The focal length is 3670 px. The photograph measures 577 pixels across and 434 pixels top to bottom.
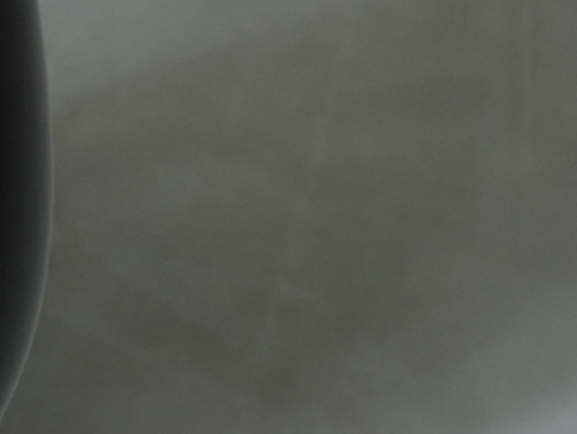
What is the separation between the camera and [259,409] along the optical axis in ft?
1.75

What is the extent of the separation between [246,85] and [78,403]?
95 mm

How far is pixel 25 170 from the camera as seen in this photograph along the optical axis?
0.46 meters

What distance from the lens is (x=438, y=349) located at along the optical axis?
0.55m

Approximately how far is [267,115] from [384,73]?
0.081 ft

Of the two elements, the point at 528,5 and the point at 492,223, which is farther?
the point at 528,5

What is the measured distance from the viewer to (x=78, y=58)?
2.027 feet

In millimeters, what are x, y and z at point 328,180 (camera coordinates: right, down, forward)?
(6, -6, 588)

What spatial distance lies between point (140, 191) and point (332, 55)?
0.05m

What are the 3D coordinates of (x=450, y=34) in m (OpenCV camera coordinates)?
(0.028, -0.031, 0.630)

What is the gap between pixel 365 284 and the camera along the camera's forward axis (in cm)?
56.4

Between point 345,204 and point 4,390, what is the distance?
4.79 inches

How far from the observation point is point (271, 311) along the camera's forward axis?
556 mm

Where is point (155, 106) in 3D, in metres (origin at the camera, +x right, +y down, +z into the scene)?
(-0.022, -0.018, 0.606)

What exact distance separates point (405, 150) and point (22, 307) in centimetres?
14.2

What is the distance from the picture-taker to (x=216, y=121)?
1.976ft

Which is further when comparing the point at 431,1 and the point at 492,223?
the point at 431,1

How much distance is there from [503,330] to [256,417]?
0.04m

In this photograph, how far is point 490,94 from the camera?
2.012 ft

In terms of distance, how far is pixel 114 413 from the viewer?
0.53 metres
